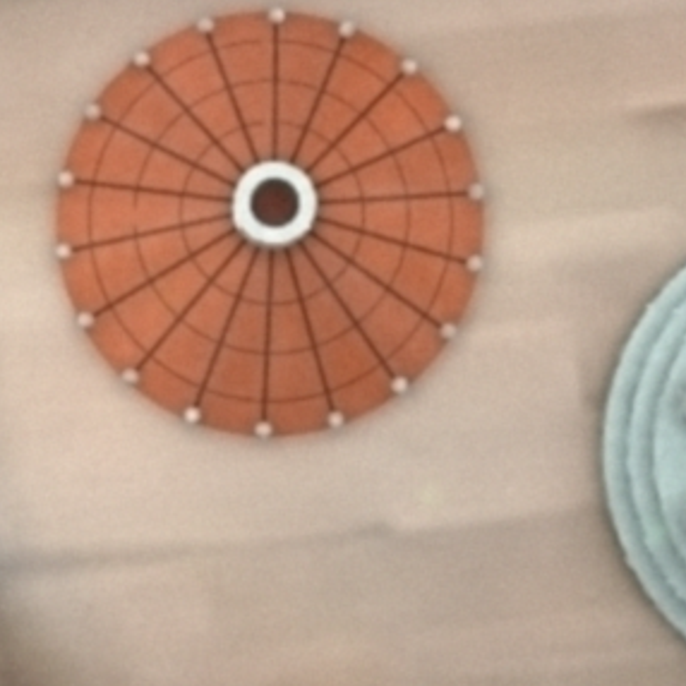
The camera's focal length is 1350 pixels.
Q: Distance of the roof at (x=173, y=233) from camera < 400mm? Format: JSON
A: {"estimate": false}
Q: Say the depth of pixel (x=615, y=46). Give it in millimeters. Format: JSON
A: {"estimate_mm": 676}
Q: Say the depth of pixel (x=51, y=464). Give it in millimeters. Format: JSON
A: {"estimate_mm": 636}
Q: How far does pixel (x=8, y=435) lie from the point of view of this shot in millimeters? Format: JSON
A: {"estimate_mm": 635}
